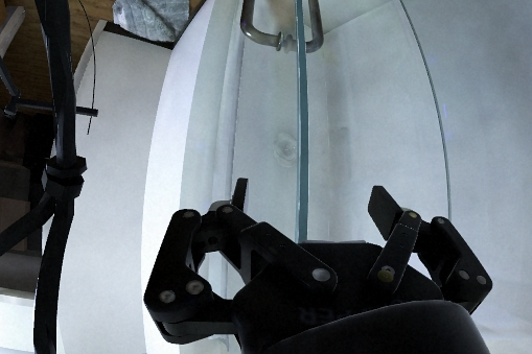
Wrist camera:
In the gripper's frame, what's the up/down move from the current aim to the glass shower door at <278, 196>?
Answer:
down: 5.3 cm
Q: Based on the wrist camera image, which vertical direction must the end effector shift to point directly at the spot at <302, 79>?
Answer:
up
Compute the left/right, up/down and forward/back components of the move to the spot at <319, 20>, in the hand frame.
Answer:
right: 5.3 cm, up: 17.7 cm and forward: 25.7 cm
Relative to the gripper, is the glass shower door at <278, 196> on the left? Write 1 for yes and 0 for no.
Answer:
1
